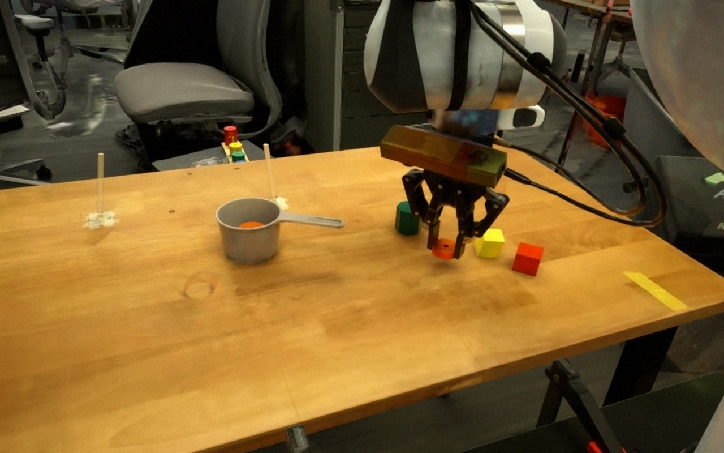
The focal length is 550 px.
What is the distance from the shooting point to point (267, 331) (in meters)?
0.623

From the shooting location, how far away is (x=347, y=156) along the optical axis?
1.057 meters

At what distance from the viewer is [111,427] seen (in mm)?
504

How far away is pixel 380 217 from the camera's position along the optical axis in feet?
2.815

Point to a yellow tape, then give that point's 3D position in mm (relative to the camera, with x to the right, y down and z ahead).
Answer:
[658,293], at (383, 87, 715)

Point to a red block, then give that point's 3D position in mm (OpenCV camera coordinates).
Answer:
(529, 266), at (222, 53, 732)

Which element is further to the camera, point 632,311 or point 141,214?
point 141,214

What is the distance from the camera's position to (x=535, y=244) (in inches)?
31.78

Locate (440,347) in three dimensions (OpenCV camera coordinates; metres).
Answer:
(0.087, 0.133, 0.613)

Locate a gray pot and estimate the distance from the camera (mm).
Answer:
(246, 242), 710 mm

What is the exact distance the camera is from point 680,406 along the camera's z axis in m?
0.486

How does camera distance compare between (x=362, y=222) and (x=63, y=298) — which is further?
(x=362, y=222)

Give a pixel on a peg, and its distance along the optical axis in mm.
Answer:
(100, 178), 792 mm

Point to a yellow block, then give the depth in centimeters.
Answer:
(493, 239), 76.1 centimeters

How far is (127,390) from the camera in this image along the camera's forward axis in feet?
1.776

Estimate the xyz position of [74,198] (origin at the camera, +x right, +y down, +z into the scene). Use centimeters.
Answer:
(-45.2, -4.4, 87.1)

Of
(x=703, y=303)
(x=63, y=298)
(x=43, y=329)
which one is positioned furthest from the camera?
(x=703, y=303)

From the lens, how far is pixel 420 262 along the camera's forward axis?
2.479ft

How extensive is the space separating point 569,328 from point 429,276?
181 millimetres

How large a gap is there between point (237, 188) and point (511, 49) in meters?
0.603

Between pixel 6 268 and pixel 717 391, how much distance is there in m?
0.807

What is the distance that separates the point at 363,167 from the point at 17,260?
1.837 ft
